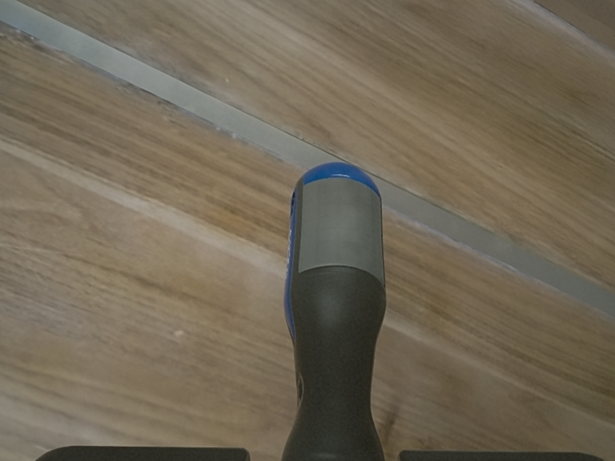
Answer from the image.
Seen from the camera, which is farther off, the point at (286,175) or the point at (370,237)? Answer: The point at (286,175)
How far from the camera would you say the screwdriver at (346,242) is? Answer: 17.3 cm
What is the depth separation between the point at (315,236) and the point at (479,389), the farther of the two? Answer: 18.6 cm
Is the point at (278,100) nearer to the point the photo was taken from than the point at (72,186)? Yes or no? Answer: No
